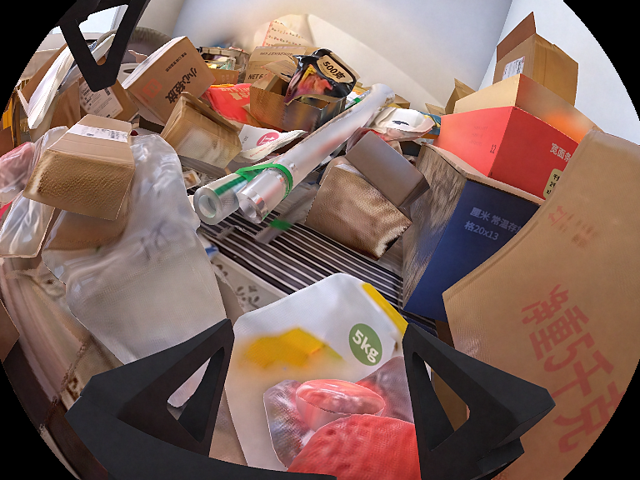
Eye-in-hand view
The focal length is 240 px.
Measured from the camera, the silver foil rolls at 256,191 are 341 millimeters away.
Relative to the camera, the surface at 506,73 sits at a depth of 375 millimeters.
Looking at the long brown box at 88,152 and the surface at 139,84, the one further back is the surface at 139,84.
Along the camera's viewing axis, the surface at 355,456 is 95 millimeters out.
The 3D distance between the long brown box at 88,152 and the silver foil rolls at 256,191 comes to 243 millimeters.
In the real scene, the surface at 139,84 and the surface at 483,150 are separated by 721 millimeters, point to point.
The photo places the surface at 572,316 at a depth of 86 millimeters.
